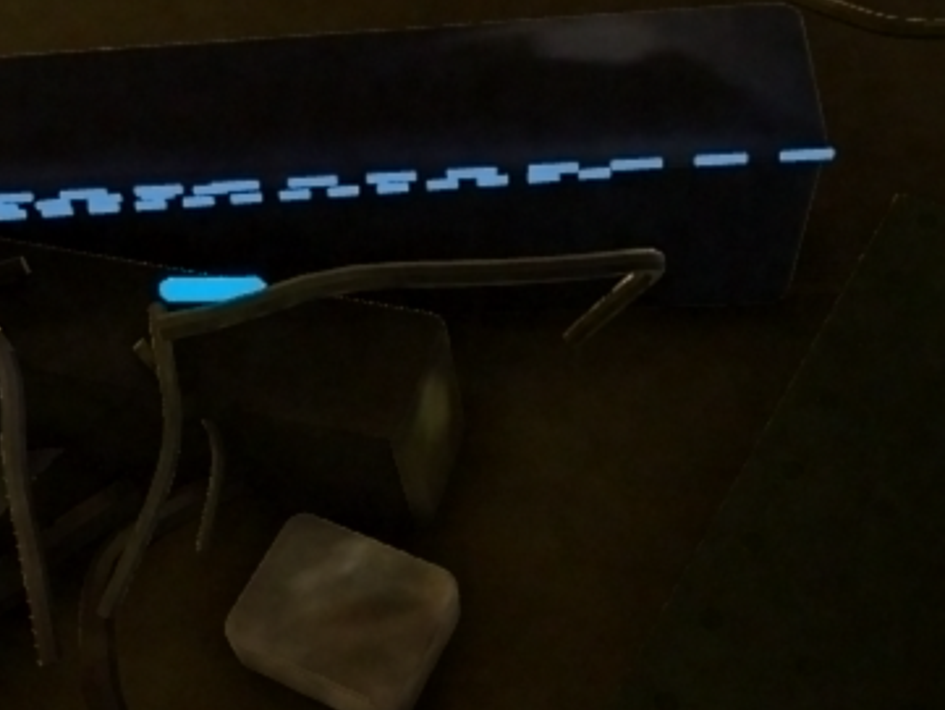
**Question:** How far should the jaws open to grab the power brick?
[A] 14 mm
[B] 53 mm
[C] 27 mm
**Answer:** B

